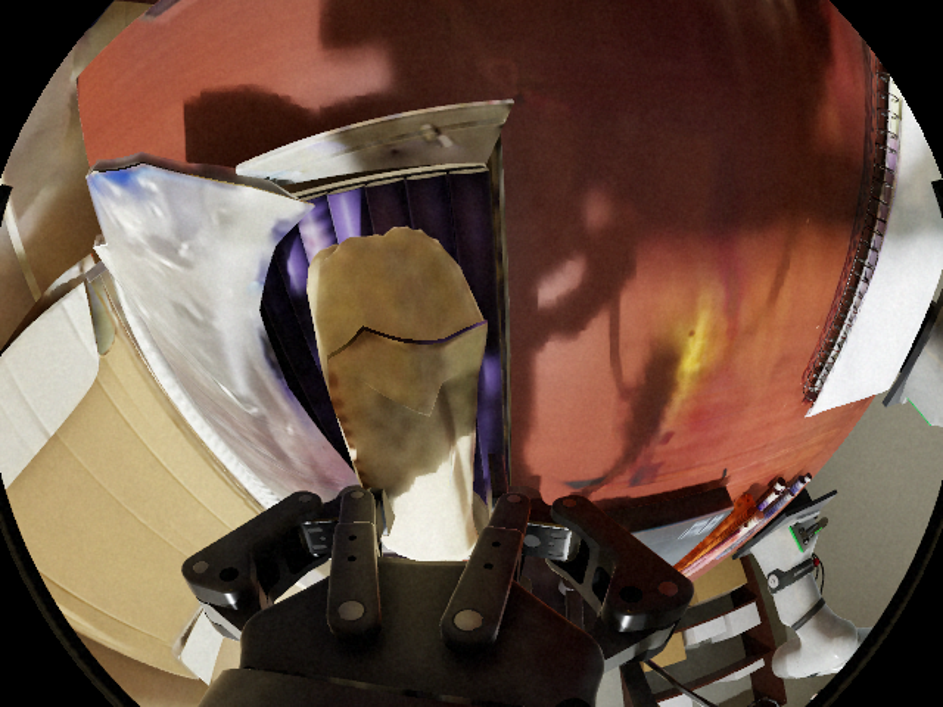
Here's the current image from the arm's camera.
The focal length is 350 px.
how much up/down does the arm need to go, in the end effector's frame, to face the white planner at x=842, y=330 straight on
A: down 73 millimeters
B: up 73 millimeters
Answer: B
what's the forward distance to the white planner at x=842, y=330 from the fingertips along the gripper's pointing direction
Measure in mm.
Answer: 14 millimeters
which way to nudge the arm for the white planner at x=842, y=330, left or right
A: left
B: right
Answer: B
